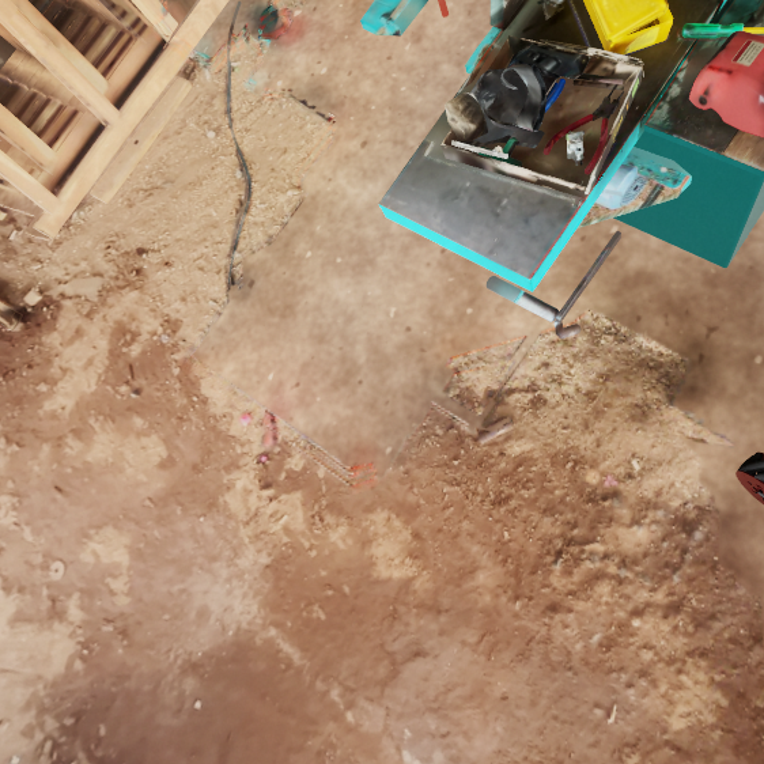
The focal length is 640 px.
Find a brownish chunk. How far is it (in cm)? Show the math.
Pixel: (461, 112)
Edges: (455, 96), (476, 138)
Apparent size = sqrt((476 - 455)^2 + (138 - 96)^2) = 47 px
Real size ≈ 8.0 cm
Depth = focal length * real size / apparent size = 640 * 8.0 / 47 = 108.9 cm
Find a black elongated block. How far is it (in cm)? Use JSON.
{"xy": [551, 59], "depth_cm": 113.7}
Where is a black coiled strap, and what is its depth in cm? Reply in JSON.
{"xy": [530, 78], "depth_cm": 112.1}
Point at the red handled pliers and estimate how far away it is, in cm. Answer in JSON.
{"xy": [605, 110], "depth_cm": 112.5}
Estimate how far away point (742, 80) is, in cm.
100.0
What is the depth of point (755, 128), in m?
1.032
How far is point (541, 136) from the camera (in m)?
1.142
